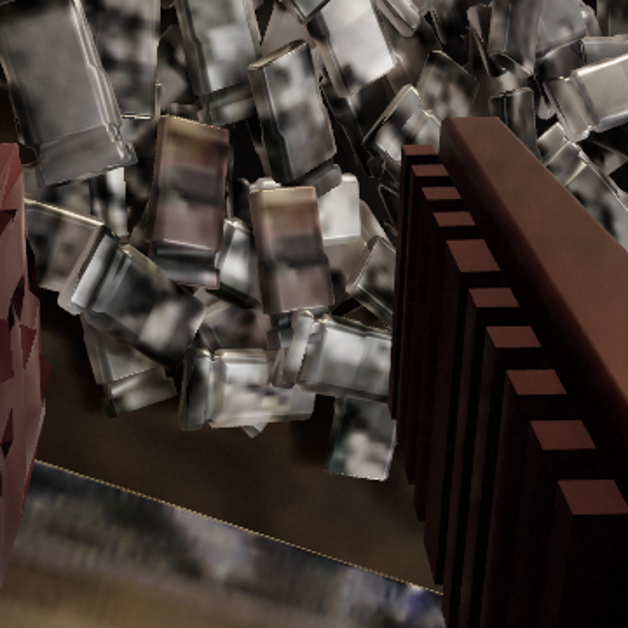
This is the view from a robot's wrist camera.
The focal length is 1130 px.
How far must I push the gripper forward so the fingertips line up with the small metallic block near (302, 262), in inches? 1.5 inches.
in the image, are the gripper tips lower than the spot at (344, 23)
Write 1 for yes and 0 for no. 1.
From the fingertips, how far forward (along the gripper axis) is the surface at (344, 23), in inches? 2.0 inches.
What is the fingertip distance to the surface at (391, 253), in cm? 5.5 centimetres.
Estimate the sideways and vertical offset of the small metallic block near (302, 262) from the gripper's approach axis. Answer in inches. 0.4 inches right, 0.6 inches down.
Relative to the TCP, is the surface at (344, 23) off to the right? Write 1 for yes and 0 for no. 1
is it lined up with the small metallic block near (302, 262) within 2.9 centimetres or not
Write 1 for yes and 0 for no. 1
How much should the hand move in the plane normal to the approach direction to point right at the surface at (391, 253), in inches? 0.8 inches right, 0.8 inches down.
